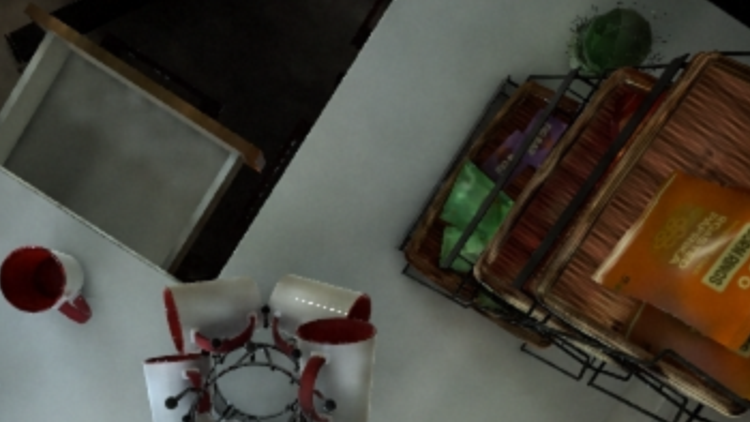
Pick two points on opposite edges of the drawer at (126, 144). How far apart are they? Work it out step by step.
Real size ~ 36.2 cm
Edge pixels: (20, 77), (218, 203)
Apparent size = sqrt((218 - 20)**2 + (203 - 77)**2) = 235 px
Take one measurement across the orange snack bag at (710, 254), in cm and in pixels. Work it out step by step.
Real size ~ 13.5 cm
Edge pixels: (678, 319), (741, 193)
Apparent size = sqrt((741 - 678)**2 + (319 - 193)**2) = 141 px
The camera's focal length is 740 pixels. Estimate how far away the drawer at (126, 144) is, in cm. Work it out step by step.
Distance from the camera = focal length * real size / apparent size = 740 * 36.2 / 235 = 114.0 cm
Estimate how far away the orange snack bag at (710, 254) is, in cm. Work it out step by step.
Distance from the camera = focal length * real size / apparent size = 740 * 13.5 / 141 = 70.9 cm
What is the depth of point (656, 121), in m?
0.731
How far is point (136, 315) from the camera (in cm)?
109.4
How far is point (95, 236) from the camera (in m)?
1.087
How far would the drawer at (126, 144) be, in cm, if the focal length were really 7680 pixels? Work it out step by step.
Distance from the camera = focal length * real size / apparent size = 7680 * 36.2 / 235 = 1183.0 cm
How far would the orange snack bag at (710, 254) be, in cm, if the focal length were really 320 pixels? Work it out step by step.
Distance from the camera = focal length * real size / apparent size = 320 * 13.5 / 141 = 30.6 cm
